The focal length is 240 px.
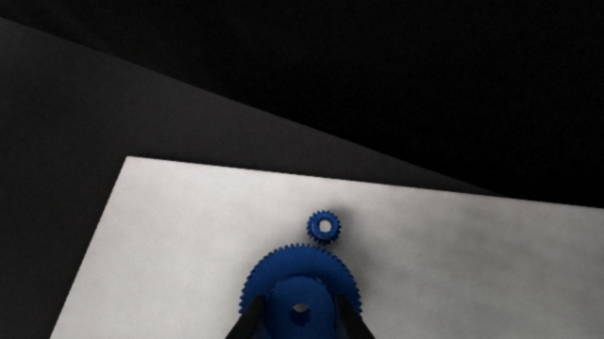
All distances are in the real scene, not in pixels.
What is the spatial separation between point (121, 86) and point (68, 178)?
0.090 m

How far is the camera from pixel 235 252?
159 mm

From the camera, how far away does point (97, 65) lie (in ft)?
0.744

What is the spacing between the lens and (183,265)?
156 mm

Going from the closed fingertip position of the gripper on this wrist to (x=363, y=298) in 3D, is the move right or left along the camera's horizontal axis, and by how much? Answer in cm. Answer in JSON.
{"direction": "right", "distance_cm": 4.1}

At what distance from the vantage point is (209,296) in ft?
0.491

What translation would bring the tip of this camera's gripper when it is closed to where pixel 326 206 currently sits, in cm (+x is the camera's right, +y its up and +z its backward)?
(1.9, 3.8, -5.5)

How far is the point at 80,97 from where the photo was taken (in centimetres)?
21.3

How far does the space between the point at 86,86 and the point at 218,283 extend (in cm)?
21.6

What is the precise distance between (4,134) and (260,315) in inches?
10.47

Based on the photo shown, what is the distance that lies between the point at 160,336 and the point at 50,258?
9.9cm

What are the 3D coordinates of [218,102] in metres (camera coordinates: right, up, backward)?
(-0.073, 0.059, -0.212)

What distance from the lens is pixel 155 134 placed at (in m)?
0.200

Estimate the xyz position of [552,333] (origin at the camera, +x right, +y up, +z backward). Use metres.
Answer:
(0.149, -0.098, -0.143)

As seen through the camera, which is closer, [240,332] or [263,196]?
[240,332]

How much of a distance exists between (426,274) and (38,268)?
25.7cm

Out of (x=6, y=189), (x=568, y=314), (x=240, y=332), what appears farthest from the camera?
(x=6, y=189)

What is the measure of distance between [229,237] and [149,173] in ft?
0.261

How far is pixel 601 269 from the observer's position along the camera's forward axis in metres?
0.156

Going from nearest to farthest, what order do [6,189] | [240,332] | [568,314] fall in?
[240,332] → [568,314] → [6,189]

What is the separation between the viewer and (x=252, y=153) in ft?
0.636

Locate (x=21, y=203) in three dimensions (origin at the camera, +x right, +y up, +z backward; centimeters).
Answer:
(-20.7, -2.5, -17.8)

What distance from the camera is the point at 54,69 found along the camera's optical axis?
0.738ft

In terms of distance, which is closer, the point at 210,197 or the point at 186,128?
the point at 210,197

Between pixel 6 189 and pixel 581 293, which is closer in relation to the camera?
pixel 581 293

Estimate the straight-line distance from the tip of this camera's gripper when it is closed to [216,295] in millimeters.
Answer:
63

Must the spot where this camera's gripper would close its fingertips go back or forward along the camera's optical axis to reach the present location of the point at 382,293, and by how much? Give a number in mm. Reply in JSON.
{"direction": "forward", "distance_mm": 35}
